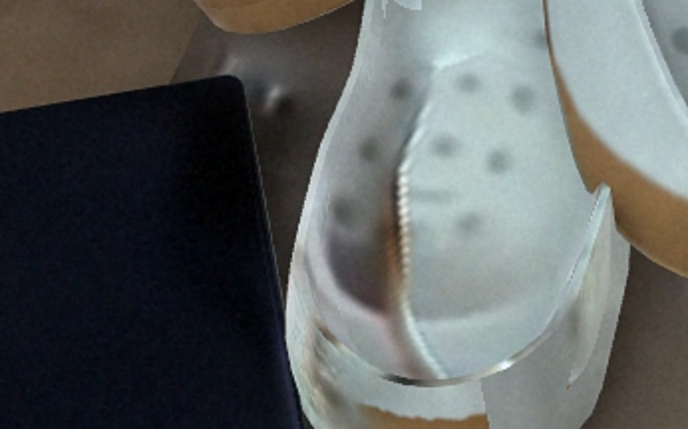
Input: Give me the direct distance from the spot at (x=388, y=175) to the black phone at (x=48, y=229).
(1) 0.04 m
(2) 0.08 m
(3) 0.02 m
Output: (2)
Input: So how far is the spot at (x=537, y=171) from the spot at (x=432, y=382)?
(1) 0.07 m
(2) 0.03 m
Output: (1)
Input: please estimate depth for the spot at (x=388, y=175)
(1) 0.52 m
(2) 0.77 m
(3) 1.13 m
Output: (2)
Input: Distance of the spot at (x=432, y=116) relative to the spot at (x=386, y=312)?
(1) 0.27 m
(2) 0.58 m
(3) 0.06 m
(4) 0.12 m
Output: (3)
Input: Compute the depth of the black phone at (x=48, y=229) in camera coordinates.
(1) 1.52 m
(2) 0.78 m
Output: (2)
